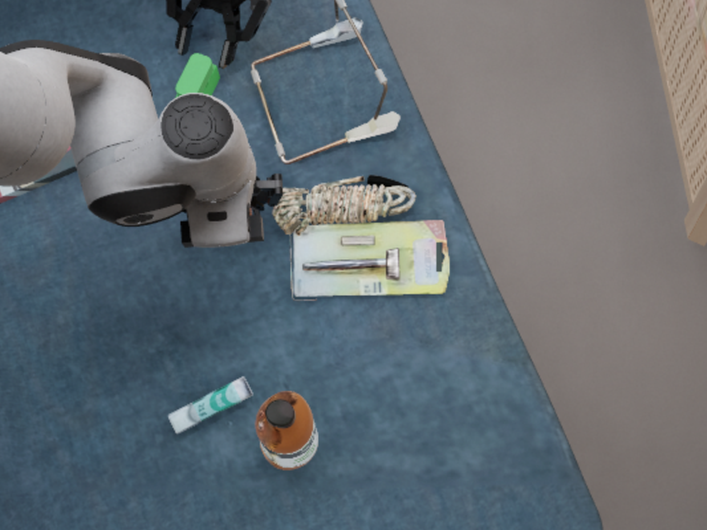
Estimate how far from the lens the yellow razor blister pack at (340, 249) is. -> 160 cm.
Distance of pixel (598, 335) from the lens? -> 233 cm.
How much farther from the camera is pixel (628, 464) than pixel (387, 288)? -> 67 cm.
Along the viewing direction, how far away is pixel (137, 135)? -> 131 cm.
Work out how far pixel (654, 202) is from the camera's viewpoint. -> 240 cm.
distance camera pixel (671, 431) -> 227 cm.
